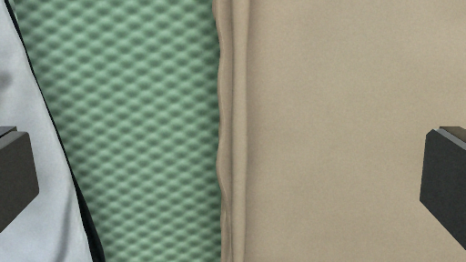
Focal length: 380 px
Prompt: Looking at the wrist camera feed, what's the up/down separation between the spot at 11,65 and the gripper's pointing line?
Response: 1.0 cm up

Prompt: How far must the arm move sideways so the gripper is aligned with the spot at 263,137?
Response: 1.4 cm to the right

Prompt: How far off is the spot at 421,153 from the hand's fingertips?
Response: about 11.1 cm

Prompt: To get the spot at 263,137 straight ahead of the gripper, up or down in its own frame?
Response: down

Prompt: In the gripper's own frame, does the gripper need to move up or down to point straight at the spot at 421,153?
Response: down

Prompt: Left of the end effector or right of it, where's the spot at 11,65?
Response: left

